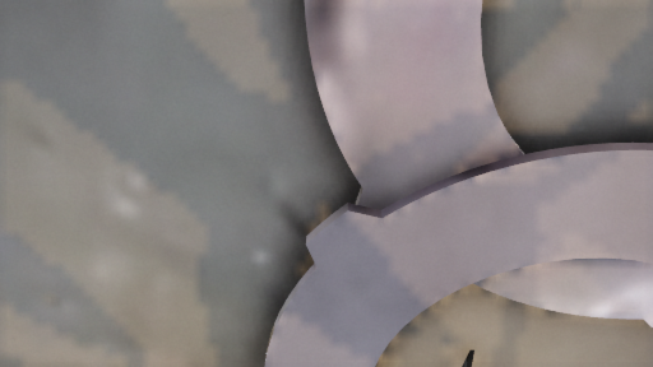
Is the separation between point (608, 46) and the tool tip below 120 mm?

yep

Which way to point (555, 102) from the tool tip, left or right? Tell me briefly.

Right!

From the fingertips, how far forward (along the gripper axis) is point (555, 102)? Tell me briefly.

Around 5 mm to go.

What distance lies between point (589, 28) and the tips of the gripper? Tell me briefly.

My estimate: 72 mm.

